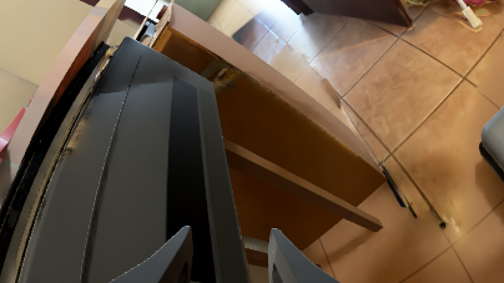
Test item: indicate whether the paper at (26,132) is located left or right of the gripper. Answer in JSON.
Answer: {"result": "left"}
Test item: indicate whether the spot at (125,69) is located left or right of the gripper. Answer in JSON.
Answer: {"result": "left"}
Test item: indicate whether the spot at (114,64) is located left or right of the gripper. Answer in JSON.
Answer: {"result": "left"}
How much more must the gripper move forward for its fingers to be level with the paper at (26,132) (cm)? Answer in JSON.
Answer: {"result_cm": 6.8}
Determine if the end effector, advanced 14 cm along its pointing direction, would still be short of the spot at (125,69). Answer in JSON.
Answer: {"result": true}
